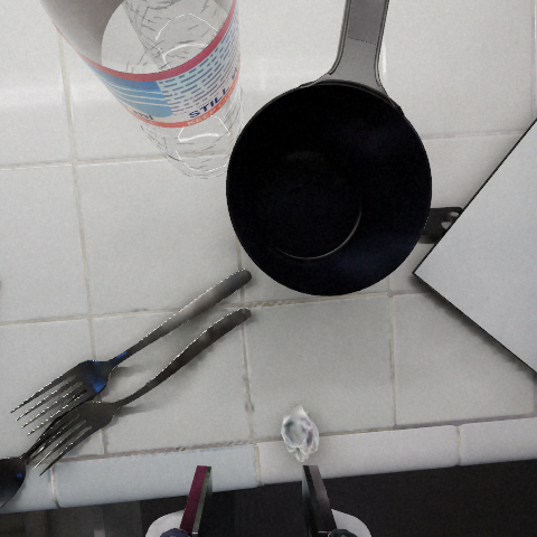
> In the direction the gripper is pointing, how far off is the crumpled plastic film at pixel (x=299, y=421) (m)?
Estimated 0.061 meters.
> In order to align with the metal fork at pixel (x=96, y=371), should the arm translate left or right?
Pretty sure it's left.
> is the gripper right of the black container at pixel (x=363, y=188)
No
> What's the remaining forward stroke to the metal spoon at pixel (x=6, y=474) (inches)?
Around 3.3 inches to go.
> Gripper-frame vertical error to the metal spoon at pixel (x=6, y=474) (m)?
Shift 0.055 meters down.
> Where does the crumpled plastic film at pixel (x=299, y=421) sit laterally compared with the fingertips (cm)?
It comes to 2.9 centimeters to the right.
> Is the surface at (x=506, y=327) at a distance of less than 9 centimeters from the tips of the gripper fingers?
No
